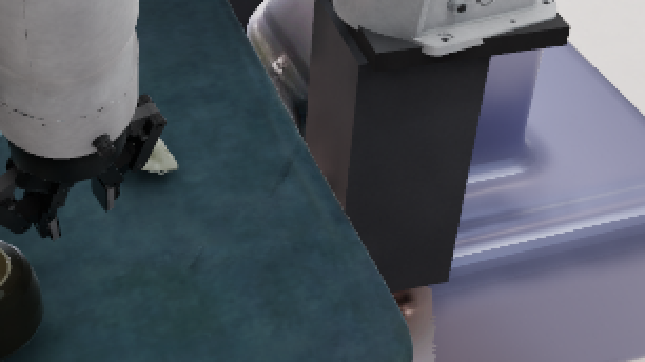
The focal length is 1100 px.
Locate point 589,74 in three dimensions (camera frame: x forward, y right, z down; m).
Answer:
(1.706, 0.404, -0.163)

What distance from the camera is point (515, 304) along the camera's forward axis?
4.629 ft

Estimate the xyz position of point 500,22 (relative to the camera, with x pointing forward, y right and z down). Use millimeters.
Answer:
(1091, 174, -156)

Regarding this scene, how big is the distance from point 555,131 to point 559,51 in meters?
0.21

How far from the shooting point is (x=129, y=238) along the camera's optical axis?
2.810ft

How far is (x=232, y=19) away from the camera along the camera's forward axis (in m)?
1.11

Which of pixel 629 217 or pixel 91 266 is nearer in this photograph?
pixel 91 266

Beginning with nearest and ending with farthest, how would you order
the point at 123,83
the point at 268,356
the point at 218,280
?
the point at 123,83
the point at 268,356
the point at 218,280

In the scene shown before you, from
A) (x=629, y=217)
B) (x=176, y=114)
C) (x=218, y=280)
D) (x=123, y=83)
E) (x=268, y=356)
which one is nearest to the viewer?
(x=123, y=83)

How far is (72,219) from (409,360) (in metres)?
0.29

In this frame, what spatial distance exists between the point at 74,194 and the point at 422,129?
403 millimetres

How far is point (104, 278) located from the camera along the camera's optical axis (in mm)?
822

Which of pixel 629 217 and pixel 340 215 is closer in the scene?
pixel 340 215

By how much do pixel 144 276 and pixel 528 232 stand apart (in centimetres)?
68.9

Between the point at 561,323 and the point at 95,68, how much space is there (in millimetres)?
1050

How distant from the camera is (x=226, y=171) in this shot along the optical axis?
36.48 inches

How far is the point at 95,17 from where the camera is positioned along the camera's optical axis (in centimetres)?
51.0

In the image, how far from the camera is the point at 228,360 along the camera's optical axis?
2.528ft

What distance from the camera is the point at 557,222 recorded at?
4.634 feet

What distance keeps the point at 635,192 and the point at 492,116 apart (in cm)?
21.1

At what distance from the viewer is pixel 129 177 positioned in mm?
912

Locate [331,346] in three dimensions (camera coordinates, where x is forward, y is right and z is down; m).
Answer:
(0.788, 0.006, 0.117)

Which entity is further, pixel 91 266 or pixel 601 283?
pixel 601 283
